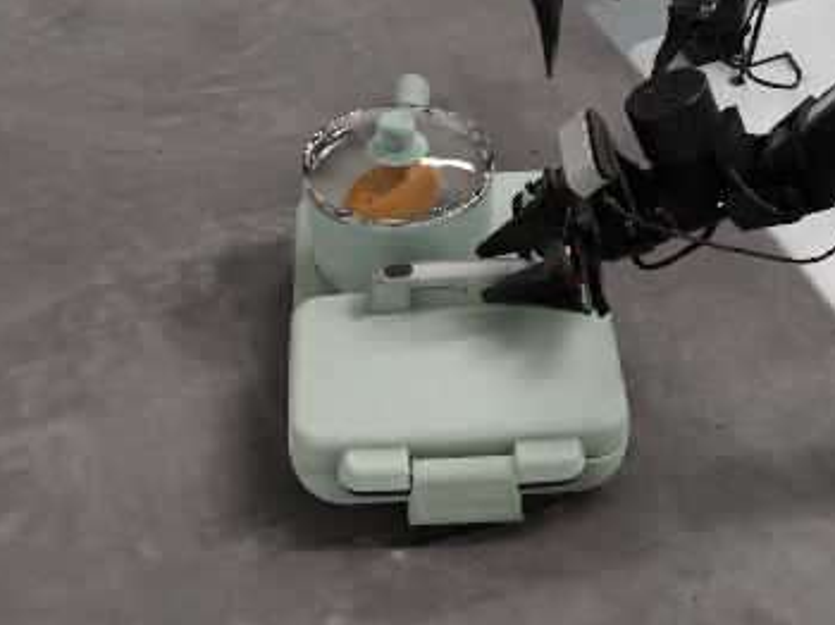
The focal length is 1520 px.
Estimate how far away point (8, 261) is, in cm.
139.2
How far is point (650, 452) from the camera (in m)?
1.22
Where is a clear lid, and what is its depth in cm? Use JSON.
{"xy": [351, 168], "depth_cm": 121.9}
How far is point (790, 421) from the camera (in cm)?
124.4
